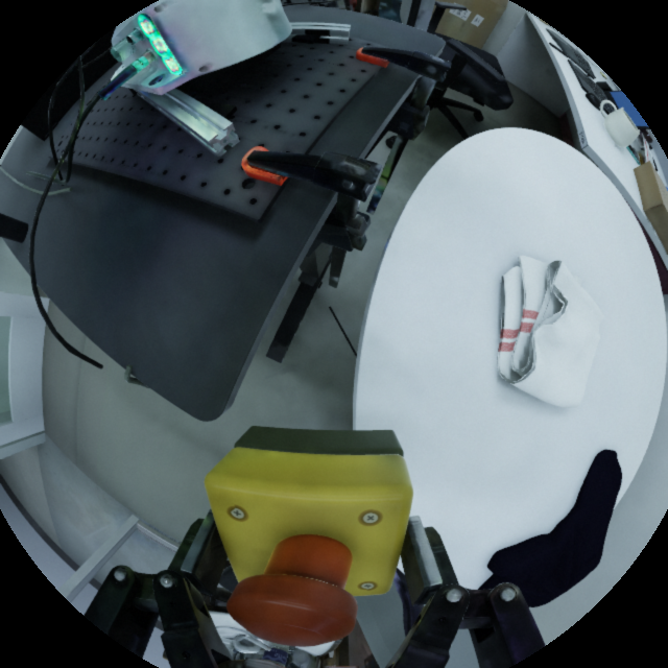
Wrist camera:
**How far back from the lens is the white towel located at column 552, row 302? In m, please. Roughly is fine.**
That's 0.23 meters.

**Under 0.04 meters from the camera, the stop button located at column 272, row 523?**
no

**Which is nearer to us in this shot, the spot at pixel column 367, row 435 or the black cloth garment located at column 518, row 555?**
It looks like the spot at pixel column 367, row 435 is nearer.

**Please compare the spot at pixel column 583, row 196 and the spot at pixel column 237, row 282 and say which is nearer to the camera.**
Going with the spot at pixel column 237, row 282.

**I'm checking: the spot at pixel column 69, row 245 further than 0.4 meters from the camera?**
no

